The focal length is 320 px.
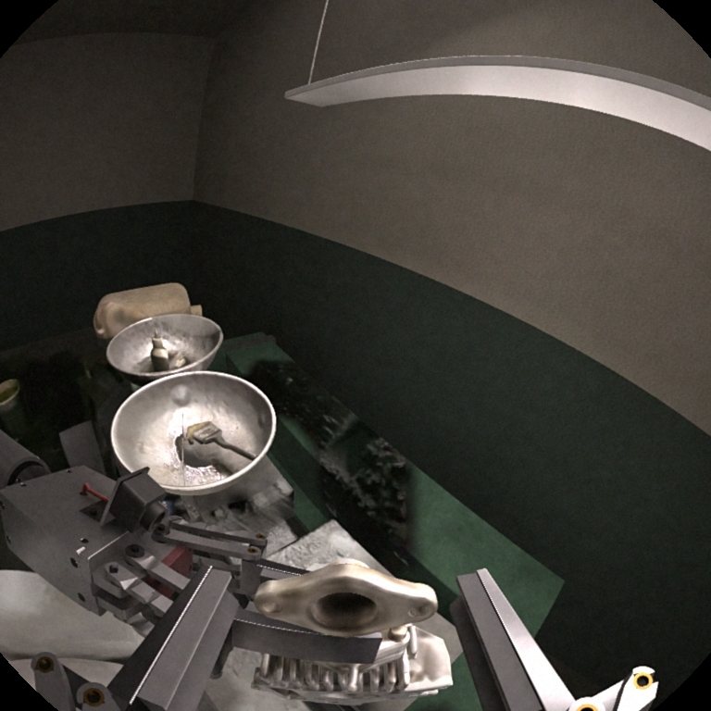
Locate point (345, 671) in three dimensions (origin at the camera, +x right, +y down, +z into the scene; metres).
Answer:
(-0.005, 0.168, 0.110)

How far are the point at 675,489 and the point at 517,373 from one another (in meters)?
0.60

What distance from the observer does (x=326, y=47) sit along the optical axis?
1.00m

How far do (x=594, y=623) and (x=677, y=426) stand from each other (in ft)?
2.87

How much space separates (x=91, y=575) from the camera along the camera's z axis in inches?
3.26

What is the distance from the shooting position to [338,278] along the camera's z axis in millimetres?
1326

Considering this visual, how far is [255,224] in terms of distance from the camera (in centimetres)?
178.8

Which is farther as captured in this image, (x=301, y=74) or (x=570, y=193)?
(x=301, y=74)

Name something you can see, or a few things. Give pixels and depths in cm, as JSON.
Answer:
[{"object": "plastic jerry can", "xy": [160, 296], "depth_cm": 85.3}, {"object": "paint brush", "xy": [206, 435], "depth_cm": 55.5}]

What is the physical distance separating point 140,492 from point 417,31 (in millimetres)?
1369

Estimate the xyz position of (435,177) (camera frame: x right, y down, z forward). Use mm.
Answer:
(249, -554, 866)

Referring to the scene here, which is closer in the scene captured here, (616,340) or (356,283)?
(616,340)

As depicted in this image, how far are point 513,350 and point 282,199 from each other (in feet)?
4.40

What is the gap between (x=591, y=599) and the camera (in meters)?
0.68

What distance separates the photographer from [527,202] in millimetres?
686

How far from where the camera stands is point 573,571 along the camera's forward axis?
74.3 cm

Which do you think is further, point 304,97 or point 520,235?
point 520,235

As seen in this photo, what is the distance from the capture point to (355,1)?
0.79 meters
